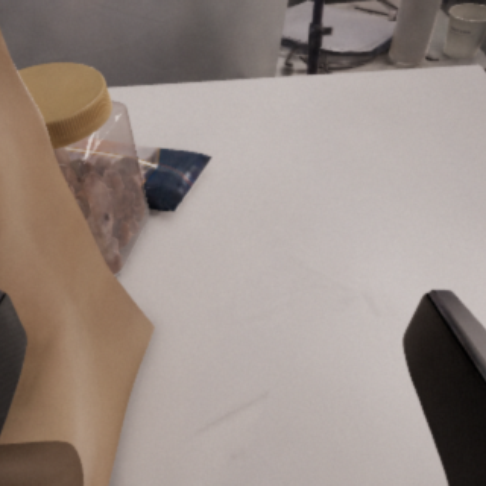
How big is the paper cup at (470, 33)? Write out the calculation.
Real size ≈ 11.0 cm
Endpoints: (467, 59), (474, 4)
Size in the image = √((474 − 467)² + (59 − 4)²) = 55 px
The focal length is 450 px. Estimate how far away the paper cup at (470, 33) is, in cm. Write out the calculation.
Distance = focal length × real size ÷ size in the image = 450 × 11.0 ÷ 55 = 90.0 cm
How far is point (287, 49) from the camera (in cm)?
100.3
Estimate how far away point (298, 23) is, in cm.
102.3
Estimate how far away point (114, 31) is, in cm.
91.8
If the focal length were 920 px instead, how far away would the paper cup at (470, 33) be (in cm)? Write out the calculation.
Distance = focal length × real size ÷ size in the image = 920 × 11.0 ÷ 55 = 184.0 cm
